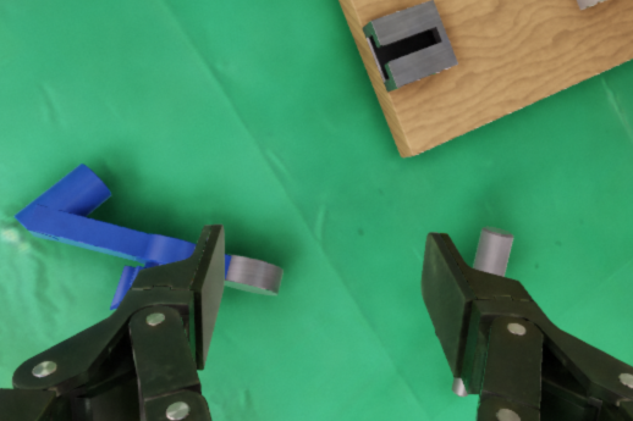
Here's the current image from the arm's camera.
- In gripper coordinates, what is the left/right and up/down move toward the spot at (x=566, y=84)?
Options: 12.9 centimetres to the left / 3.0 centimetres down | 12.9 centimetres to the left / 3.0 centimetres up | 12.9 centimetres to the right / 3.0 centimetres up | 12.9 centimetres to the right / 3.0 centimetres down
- 12.9 centimetres to the right / 3.0 centimetres up
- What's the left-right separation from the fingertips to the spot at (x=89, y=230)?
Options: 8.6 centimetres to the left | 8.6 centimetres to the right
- 8.6 centimetres to the left
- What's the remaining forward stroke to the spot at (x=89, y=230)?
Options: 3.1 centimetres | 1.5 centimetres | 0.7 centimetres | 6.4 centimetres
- 3.1 centimetres
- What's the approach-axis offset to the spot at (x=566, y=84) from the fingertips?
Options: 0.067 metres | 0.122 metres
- 0.122 metres
